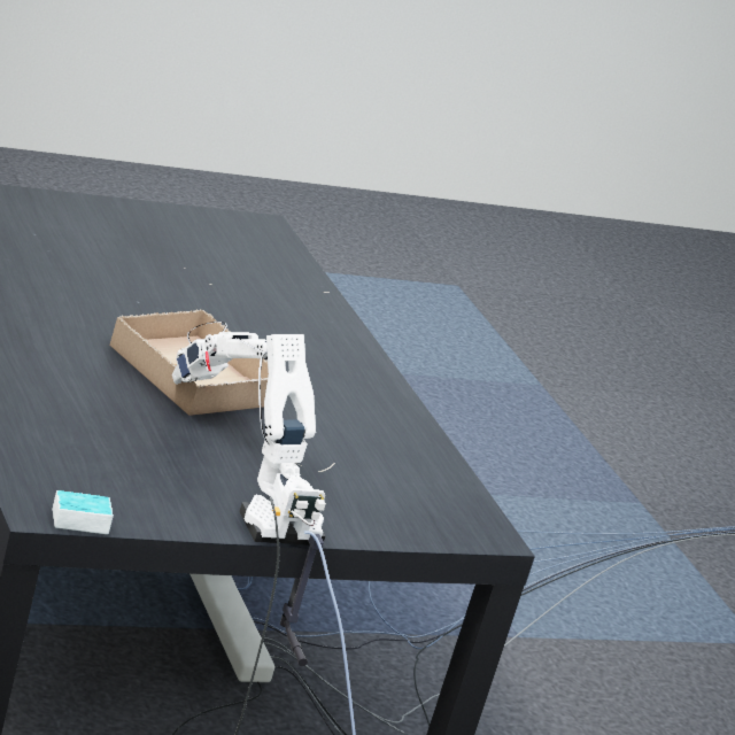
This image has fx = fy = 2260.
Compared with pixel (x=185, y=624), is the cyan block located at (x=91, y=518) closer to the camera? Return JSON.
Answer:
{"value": true}
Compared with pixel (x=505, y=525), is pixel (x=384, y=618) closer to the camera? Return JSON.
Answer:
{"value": false}
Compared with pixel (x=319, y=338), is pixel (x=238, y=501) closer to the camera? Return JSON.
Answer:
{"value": true}
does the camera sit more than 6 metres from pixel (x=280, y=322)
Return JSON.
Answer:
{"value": false}
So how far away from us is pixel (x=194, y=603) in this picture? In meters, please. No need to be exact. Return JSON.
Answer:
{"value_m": 3.8}
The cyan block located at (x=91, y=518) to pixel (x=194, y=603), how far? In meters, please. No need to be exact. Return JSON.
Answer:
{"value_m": 0.8}
